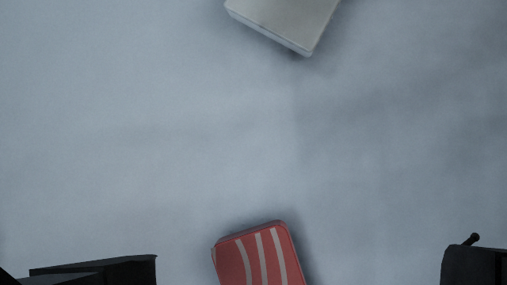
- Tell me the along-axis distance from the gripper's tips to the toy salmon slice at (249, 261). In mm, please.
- 74 mm
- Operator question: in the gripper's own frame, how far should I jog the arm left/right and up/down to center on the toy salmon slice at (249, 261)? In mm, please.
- 15 mm to the left; 15 mm down
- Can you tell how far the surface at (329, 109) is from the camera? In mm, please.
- 217 mm
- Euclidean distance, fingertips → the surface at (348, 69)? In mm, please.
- 101 mm
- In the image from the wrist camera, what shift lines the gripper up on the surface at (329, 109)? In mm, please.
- 11 mm to the right; 35 mm up
